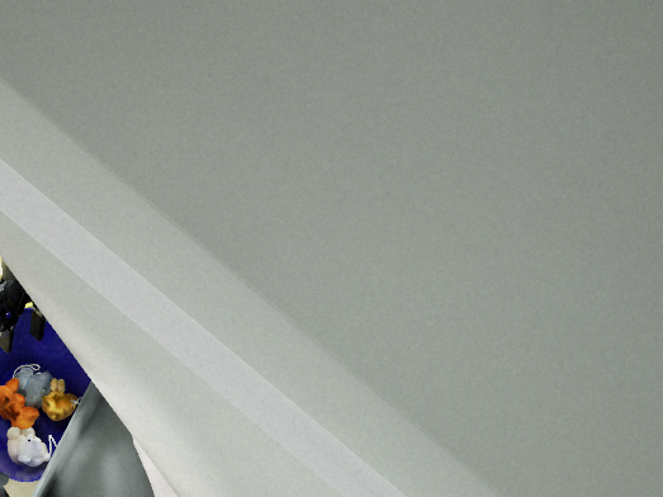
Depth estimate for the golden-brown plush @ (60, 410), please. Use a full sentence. From where the picture was taken, the golden-brown plush @ (60, 410) is about 3.89 m away.
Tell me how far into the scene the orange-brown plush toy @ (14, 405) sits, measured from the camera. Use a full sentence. The estimated depth of the orange-brown plush toy @ (14, 405) from the camera is 3.88 m.
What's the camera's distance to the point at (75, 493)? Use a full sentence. In camera coordinates, the point at (75, 493) has a depth of 3.66 m.
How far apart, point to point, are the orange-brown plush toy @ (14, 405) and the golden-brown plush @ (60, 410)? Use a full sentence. Taking depth into account, the orange-brown plush toy @ (14, 405) and the golden-brown plush @ (60, 410) are 0.06 m apart.
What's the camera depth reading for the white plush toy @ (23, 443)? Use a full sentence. Measured from the camera, the white plush toy @ (23, 443) is 3.85 m away.
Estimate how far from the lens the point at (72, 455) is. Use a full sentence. By my estimate, the point at (72, 455) is 3.67 m from the camera.
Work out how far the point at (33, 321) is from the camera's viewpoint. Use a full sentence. The range from the camera to the point at (33, 321) is 3.84 m.
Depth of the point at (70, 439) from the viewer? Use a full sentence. The image puts the point at (70, 439) at a depth of 3.65 m.
